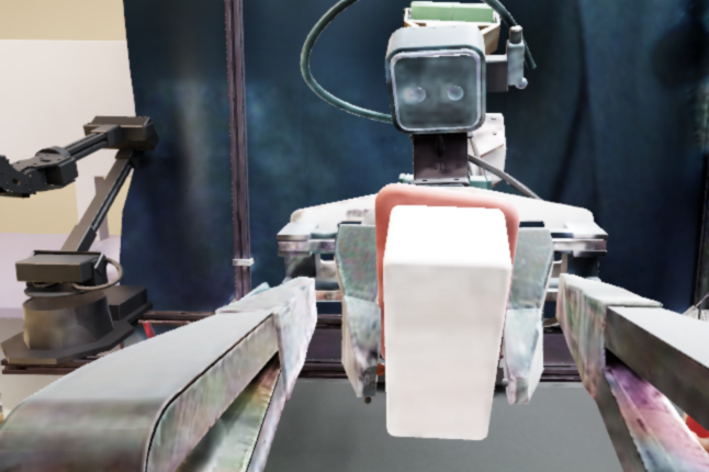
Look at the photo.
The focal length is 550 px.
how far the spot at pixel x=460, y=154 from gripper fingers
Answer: 5.8 inches.
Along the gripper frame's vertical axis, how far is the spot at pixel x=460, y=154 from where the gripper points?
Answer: 0.7 inches down.
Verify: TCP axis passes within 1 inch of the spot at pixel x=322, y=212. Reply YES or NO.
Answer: NO.
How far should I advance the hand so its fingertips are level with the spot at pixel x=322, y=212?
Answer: 4.8 inches.
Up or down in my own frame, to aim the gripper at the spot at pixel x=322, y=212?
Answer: Down.
